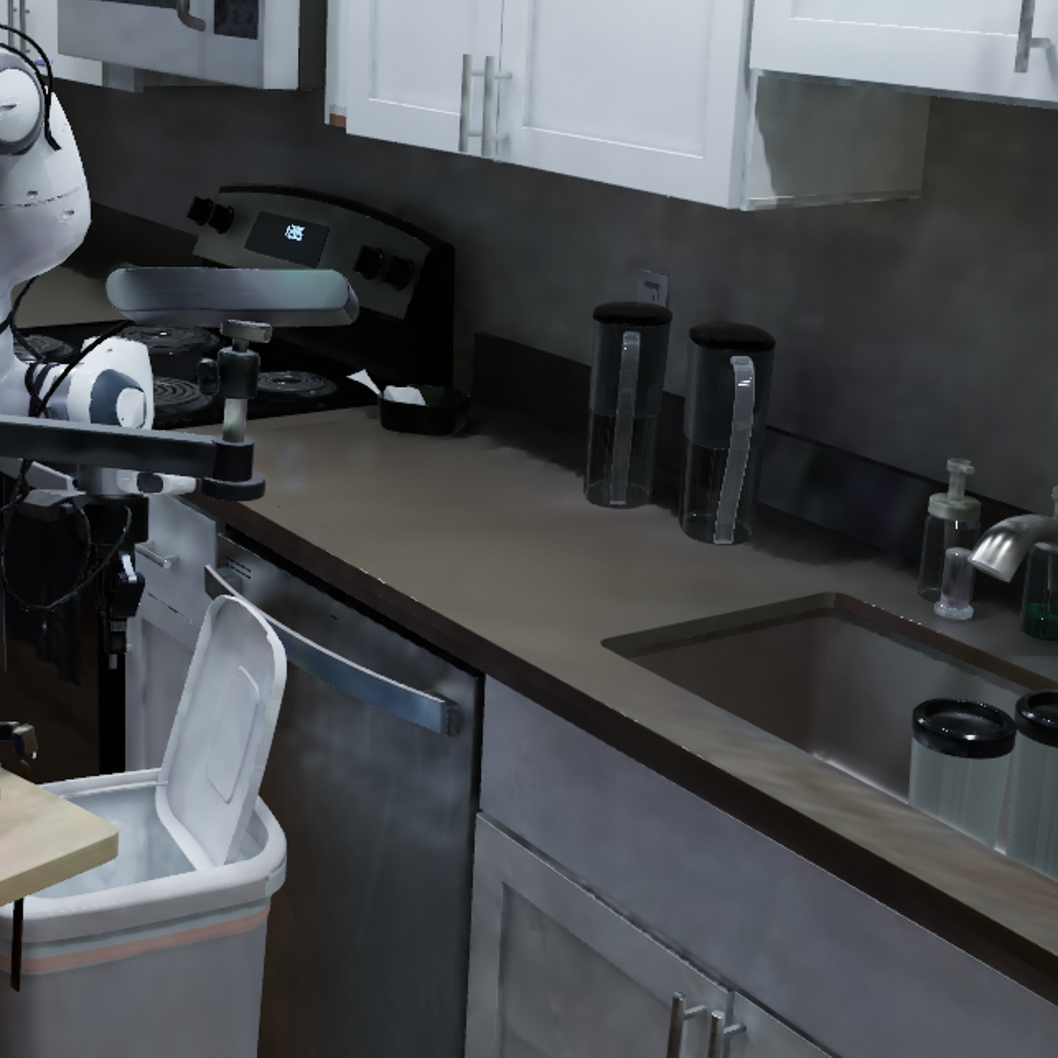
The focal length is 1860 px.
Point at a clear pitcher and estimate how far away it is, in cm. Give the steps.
Location: (734, 401)
Edge pixels: (711, 543), (733, 323)
Span in pixels = sqrt((733 - 711)^2 + (543 - 323)^2) = 221 px
Actual span ≈ 28.1 cm
Depth = focal length * actual span / span in pixels = 1860 * 28.1 / 221 = 236.5 cm
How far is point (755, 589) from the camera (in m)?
2.198
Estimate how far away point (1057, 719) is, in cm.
178.7
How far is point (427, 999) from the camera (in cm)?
219.0
